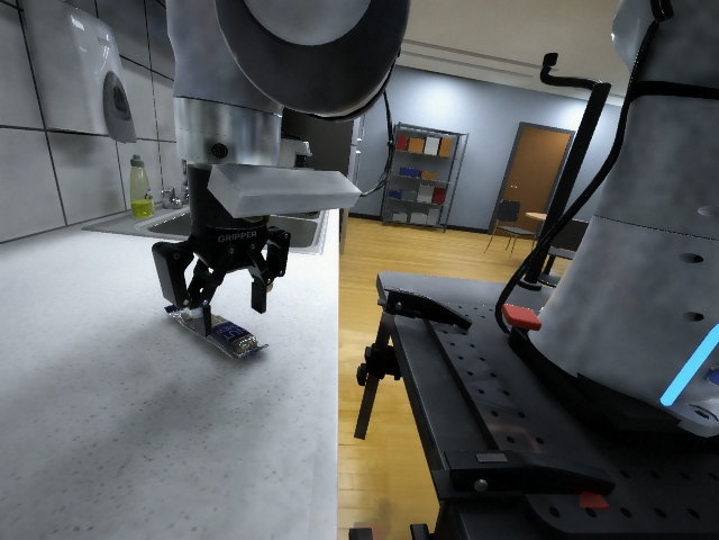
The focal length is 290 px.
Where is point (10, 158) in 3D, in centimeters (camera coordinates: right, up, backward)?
(-64.5, 20.7, -54.1)

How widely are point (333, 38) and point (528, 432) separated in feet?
0.997

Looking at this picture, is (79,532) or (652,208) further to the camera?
(652,208)

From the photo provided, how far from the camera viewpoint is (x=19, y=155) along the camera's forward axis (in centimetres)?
55.5

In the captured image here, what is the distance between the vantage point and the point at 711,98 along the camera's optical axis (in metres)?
0.207

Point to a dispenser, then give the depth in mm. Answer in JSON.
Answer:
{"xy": [118, 126], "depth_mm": 648}

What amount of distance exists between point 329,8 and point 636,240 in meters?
0.277

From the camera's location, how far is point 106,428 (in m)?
0.242

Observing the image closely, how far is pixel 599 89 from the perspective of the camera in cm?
48.6

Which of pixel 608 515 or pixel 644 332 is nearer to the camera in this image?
pixel 608 515

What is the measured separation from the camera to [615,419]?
0.230m

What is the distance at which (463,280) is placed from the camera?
603 millimetres

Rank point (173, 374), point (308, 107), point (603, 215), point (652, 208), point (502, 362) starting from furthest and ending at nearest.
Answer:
point (502, 362), point (173, 374), point (603, 215), point (652, 208), point (308, 107)

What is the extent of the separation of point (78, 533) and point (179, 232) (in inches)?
34.33

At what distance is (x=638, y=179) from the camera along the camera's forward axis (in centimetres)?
23.6

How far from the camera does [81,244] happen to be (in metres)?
0.589

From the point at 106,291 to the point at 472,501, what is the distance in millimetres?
529

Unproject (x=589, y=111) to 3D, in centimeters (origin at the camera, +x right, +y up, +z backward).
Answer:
(39.3, 27.0, -50.0)

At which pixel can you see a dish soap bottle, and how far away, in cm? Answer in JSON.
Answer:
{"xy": [138, 209], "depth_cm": 78.0}
